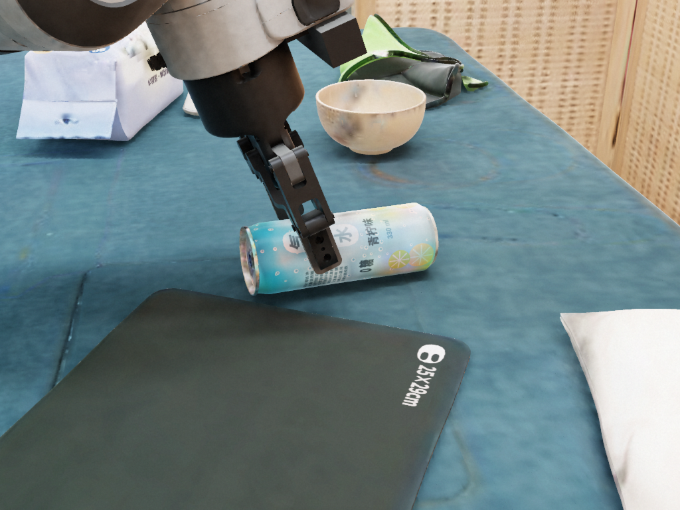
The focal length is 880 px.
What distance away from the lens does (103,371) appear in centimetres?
59.0

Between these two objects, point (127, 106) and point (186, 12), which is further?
point (127, 106)

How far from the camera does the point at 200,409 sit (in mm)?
553

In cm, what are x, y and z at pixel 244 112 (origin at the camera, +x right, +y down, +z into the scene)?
(-6.3, -9.3, 58.1)

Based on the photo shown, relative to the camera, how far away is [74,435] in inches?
20.88

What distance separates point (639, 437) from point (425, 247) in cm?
25.2

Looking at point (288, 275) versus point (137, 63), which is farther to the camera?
point (137, 63)

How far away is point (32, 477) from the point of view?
498 millimetres

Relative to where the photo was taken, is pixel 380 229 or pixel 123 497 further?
pixel 380 229

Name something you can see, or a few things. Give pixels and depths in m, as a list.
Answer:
- beige bowl [392,118]: 0.900 m

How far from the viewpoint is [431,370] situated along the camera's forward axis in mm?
590

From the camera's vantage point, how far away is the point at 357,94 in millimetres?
1001

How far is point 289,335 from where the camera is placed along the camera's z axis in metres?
0.628

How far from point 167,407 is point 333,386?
0.107 meters

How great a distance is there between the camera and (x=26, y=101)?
3.107ft

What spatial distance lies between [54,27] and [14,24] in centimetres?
2.6

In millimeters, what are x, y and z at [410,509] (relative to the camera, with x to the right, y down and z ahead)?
(38, 137, 476)
